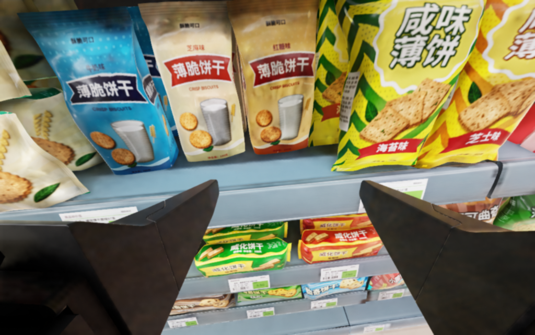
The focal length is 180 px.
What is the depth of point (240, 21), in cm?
18.1
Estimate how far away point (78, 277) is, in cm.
4.3
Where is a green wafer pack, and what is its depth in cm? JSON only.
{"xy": [270, 255], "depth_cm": 33.3}
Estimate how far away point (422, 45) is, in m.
0.139
